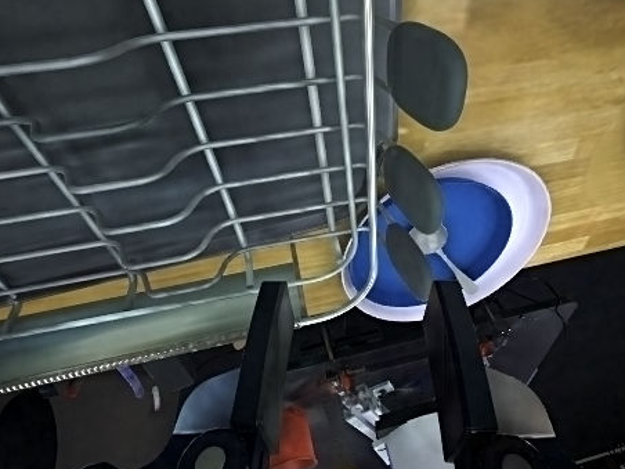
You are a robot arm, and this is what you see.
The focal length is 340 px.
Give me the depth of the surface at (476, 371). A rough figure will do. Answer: 7cm
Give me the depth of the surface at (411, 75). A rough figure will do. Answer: 14cm
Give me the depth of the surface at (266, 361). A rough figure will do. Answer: 8cm
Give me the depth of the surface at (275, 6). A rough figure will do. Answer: 20cm
